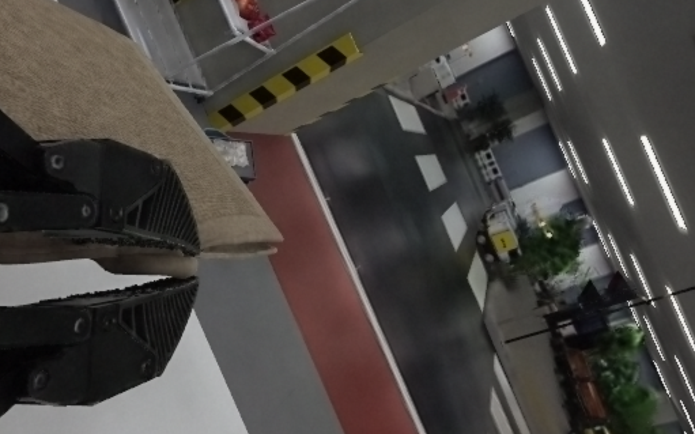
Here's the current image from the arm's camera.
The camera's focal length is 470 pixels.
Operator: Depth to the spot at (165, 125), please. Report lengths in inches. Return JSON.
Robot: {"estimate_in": 10.3}
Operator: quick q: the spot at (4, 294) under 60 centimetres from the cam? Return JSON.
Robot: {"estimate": true}
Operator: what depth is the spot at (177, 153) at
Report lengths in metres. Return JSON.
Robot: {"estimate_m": 0.247}
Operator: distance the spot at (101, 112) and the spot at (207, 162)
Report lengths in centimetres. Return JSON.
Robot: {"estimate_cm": 5.9}
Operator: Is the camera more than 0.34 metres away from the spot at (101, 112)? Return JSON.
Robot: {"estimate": false}
